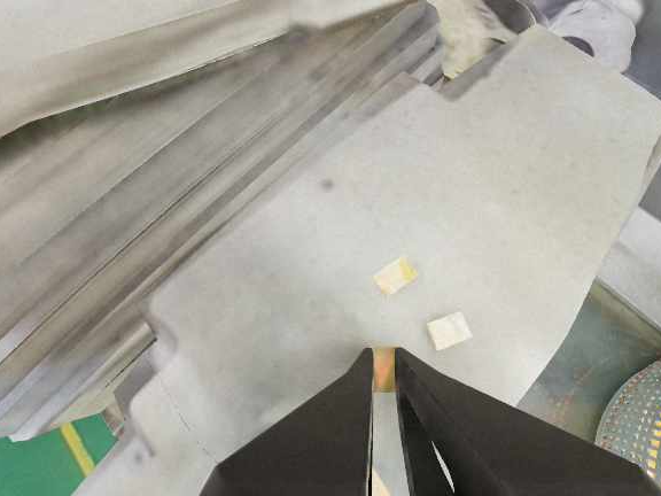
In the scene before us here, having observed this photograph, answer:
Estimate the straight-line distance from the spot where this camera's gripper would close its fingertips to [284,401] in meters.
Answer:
0.043

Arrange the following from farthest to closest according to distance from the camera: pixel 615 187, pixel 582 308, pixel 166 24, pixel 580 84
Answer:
pixel 582 308 → pixel 580 84 → pixel 615 187 → pixel 166 24

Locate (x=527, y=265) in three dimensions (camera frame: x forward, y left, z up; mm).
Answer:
(118, -97, -9)

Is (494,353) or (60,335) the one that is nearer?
(494,353)

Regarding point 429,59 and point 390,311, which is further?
point 429,59

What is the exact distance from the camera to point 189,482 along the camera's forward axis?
0.368 feet

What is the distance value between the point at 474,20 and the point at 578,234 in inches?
9.67

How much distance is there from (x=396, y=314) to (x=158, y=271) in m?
0.146

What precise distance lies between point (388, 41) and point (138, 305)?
240mm

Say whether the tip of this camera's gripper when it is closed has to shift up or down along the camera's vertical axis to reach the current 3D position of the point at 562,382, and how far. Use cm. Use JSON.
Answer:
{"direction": "down", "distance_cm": 6.8}

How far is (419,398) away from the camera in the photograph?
6.2cm

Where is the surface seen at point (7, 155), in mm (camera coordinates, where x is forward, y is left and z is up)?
(115, 115, 34)

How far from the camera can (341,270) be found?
0.131m

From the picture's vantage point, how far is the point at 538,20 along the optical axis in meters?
0.284

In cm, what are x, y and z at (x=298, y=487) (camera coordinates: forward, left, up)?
(3.0, 0.3, -2.6)

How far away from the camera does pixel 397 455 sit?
10.5 centimetres

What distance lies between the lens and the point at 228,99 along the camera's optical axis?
152 mm

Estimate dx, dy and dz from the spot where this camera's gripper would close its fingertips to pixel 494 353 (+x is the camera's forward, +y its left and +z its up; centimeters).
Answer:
(0.7, -5.1, -0.2)

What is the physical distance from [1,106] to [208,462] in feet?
0.435

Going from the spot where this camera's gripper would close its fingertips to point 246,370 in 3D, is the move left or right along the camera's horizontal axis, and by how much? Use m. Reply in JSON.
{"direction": "left", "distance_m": 0.054}

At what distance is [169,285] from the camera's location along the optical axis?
0.129 meters

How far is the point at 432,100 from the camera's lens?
161 mm

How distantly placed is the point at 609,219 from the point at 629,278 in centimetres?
16.9

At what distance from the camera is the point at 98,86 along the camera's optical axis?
0.099 metres

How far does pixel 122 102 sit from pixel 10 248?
77 millimetres

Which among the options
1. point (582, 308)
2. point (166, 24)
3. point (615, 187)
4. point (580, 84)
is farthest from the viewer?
point (582, 308)

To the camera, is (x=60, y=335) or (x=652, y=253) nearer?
(x=60, y=335)
